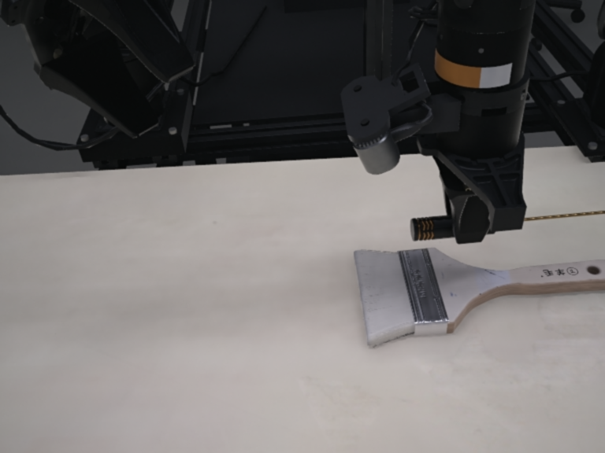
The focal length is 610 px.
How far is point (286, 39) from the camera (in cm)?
101.7
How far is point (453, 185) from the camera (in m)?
0.43
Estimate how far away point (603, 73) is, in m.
0.67
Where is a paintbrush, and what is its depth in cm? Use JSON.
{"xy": [391, 285], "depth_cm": 53.8}
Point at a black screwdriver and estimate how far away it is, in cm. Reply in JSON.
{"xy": [439, 226], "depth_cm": 48.7}
